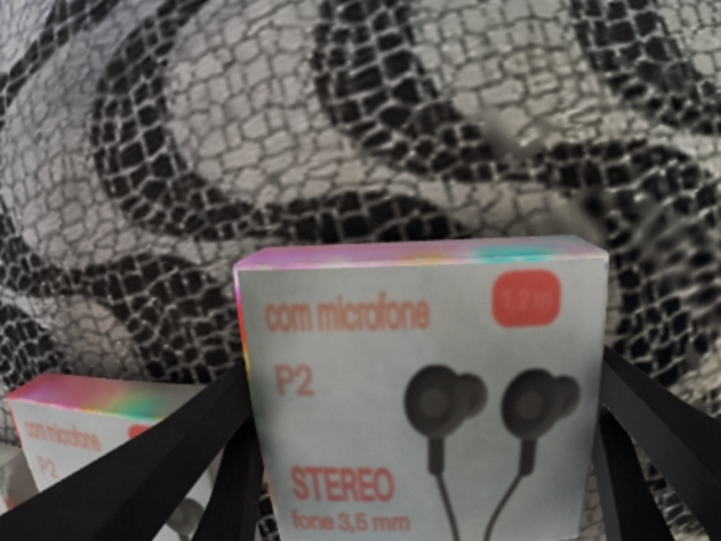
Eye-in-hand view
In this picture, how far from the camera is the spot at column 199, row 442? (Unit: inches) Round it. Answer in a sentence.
Measured from the camera, the spot at column 199, row 442 is 3 in away.
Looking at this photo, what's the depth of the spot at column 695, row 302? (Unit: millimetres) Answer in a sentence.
The estimated depth of the spot at column 695, row 302 from the camera is 120 mm.
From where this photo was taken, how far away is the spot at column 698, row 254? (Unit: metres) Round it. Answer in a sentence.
The estimated depth of the spot at column 698, row 254 from the camera is 0.12 m.
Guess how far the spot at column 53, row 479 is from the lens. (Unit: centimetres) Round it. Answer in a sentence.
The spot at column 53, row 479 has a depth from the camera of 13 cm.
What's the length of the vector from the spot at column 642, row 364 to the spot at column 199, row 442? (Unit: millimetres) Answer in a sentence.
As the crow flies, the spot at column 642, row 364 to the spot at column 199, row 442 is 119 mm.
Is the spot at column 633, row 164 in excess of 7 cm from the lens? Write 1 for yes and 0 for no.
1
